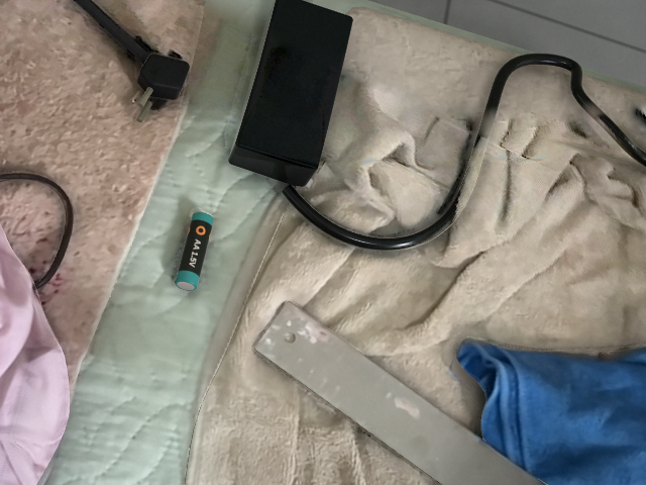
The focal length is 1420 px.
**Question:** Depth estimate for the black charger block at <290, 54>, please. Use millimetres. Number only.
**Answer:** 924

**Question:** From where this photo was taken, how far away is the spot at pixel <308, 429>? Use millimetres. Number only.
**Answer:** 850

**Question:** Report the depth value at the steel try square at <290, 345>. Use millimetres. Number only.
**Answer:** 866

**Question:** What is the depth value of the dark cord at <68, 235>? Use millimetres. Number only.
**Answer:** 854

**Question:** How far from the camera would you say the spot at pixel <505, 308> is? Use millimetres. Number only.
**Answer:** 921

